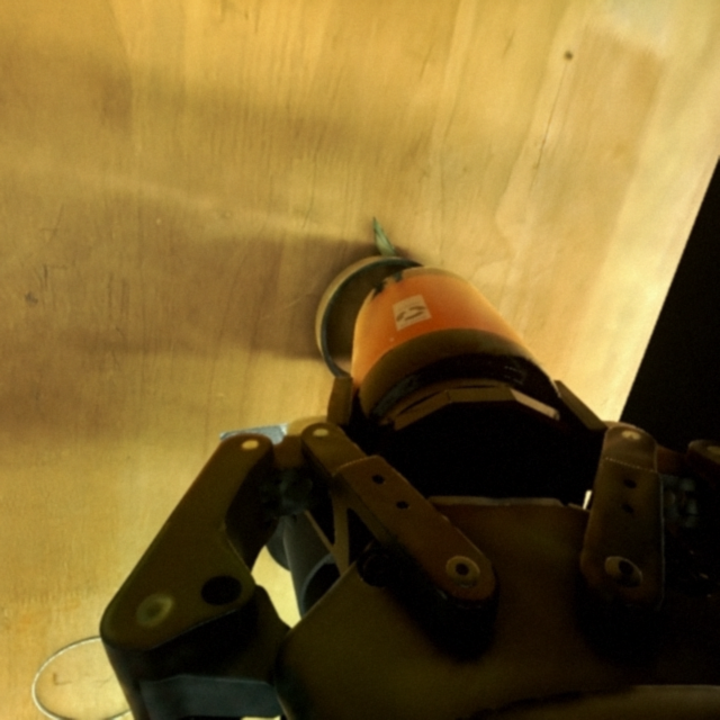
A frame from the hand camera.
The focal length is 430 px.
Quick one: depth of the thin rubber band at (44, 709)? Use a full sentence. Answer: From where the picture was taken, the thin rubber band at (44, 709) is about 291 mm away.
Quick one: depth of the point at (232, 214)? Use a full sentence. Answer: From where the picture was taken, the point at (232, 214) is about 228 mm away.
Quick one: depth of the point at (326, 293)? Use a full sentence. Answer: From where the picture was taken, the point at (326, 293) is about 249 mm away.
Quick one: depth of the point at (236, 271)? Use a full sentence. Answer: From where the picture was taken, the point at (236, 271) is about 238 mm away.
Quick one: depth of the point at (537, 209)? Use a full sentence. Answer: From where the picture was taken, the point at (537, 209) is about 280 mm away.
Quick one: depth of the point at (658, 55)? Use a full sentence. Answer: From where the picture was taken, the point at (658, 55) is about 270 mm away.
